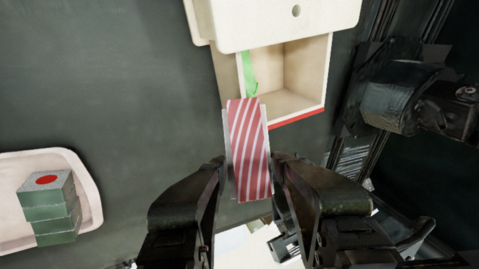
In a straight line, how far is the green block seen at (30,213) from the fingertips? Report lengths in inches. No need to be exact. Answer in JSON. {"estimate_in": 10}
